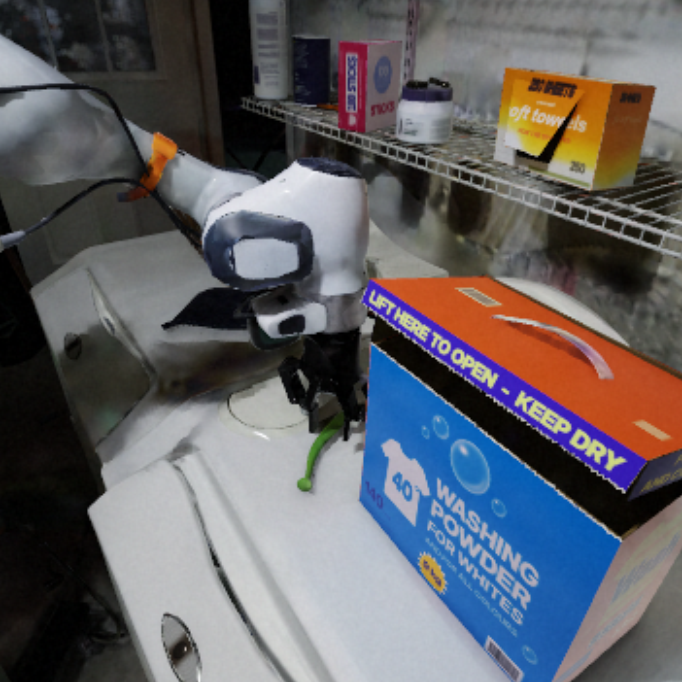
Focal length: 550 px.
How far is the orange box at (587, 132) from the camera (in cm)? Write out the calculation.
True size ≈ 19.9 cm
Edges: (499, 120), (642, 140)
Size in pixels = √((642 - 499)² + (140 - 120)²) = 144 px
Distance from the camera = focal length · true size / size in pixels = 550 · 19.9 / 144 = 76.0 cm
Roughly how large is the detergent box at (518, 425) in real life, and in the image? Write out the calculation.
True size ≈ 31.3 cm
Edges: (423, 580), (582, 323)
Size in pixels = √((582 - 423)² + (580 - 323)²) = 302 px
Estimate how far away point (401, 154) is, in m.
1.398
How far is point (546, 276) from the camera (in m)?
1.179
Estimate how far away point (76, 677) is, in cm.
136.2
